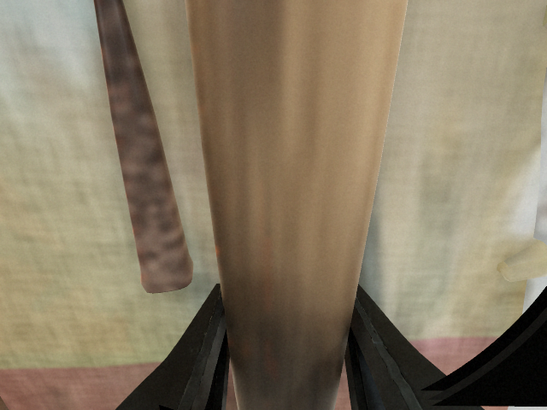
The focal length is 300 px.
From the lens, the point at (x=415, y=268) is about 11 cm away.
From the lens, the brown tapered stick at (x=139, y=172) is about 8 cm away.
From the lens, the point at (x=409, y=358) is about 7 cm away.
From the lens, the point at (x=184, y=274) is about 10 cm away.
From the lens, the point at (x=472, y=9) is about 8 cm away.
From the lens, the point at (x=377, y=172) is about 7 cm away.
